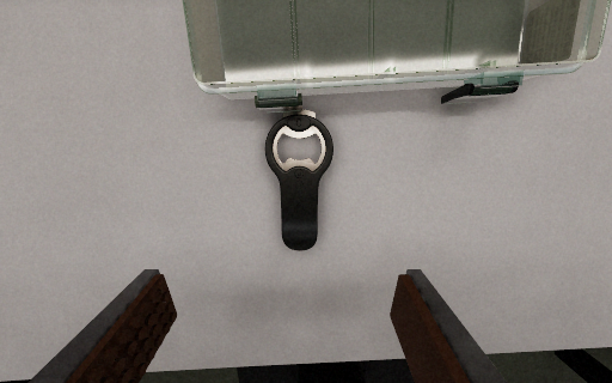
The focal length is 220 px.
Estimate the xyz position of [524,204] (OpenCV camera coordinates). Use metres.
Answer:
(0.161, 0.009, 0.162)

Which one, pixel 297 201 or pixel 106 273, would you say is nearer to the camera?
pixel 297 201

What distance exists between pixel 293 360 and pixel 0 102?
0.288 metres

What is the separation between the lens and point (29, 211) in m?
0.164

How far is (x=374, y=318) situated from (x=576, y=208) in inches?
6.79

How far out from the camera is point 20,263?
0.173 meters

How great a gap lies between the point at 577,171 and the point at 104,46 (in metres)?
0.333

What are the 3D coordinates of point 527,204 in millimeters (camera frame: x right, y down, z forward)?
(164, 9, 162)

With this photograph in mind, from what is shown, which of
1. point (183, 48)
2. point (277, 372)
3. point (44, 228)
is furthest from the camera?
point (277, 372)

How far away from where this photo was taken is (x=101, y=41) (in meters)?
0.140

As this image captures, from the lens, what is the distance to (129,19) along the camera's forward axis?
137 millimetres

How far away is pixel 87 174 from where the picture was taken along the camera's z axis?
0.518 ft

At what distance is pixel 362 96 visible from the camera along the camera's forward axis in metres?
0.147

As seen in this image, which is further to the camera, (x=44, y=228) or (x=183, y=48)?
(x=44, y=228)

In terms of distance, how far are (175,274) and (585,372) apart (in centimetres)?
158.2

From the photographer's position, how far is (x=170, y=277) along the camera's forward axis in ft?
0.574

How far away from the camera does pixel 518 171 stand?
15.7 cm
